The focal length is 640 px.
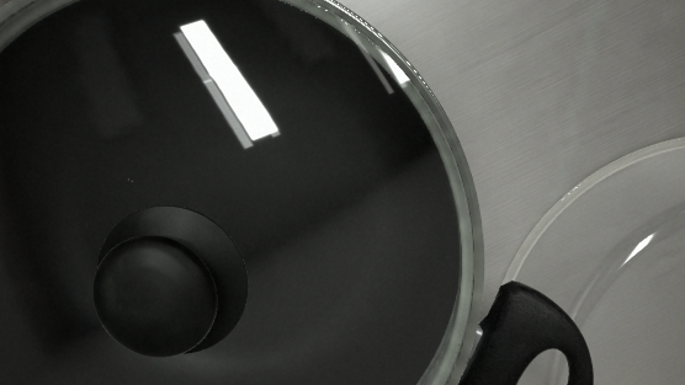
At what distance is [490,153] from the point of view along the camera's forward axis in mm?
377

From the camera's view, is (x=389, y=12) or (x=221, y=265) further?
(x=389, y=12)

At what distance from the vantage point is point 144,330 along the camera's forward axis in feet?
0.728

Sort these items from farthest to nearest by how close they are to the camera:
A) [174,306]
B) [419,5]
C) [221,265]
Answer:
[419,5] → [221,265] → [174,306]

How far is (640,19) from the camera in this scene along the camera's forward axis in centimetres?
36.5

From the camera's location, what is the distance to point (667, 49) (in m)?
0.368

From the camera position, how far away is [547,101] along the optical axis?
37.2cm

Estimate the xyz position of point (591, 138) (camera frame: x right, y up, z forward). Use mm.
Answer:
(146, 31, 377)

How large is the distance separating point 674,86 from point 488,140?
0.359 ft

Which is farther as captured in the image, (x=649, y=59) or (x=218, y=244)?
(x=649, y=59)

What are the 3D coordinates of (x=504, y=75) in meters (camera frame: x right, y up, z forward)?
(0.092, 0.067, 0.369)

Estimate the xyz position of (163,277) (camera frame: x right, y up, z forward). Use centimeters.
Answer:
(-6.2, -3.0, 22.0)

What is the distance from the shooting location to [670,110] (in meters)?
0.375

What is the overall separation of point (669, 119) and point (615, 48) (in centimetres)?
5.3

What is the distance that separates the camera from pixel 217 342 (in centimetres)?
25.0

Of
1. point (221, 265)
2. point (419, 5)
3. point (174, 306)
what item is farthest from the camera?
point (419, 5)

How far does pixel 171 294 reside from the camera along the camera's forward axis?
220 mm

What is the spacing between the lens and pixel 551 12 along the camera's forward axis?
0.364 meters

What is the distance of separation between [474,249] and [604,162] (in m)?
0.157

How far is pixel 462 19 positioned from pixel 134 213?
217 mm

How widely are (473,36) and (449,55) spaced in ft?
0.057

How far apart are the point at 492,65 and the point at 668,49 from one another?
100 millimetres

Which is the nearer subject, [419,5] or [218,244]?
[218,244]
